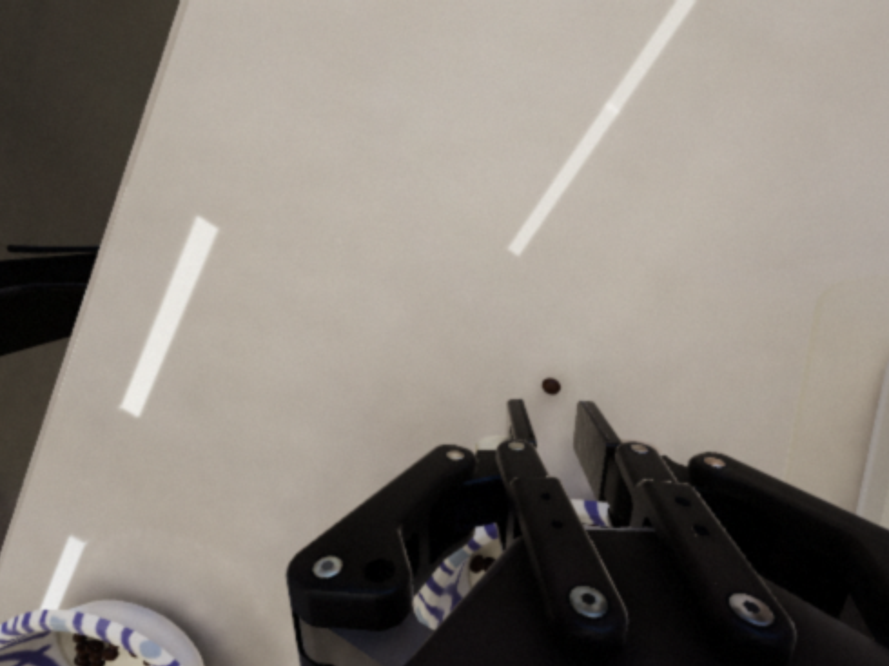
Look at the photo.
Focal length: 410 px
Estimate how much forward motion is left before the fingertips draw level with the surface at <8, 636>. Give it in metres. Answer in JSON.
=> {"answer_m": 0.008}
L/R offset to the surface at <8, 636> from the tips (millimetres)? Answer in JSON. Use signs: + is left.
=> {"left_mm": 292}
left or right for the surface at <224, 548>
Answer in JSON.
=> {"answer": "left"}
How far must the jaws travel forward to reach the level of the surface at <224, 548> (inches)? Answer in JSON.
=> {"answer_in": 1.6}
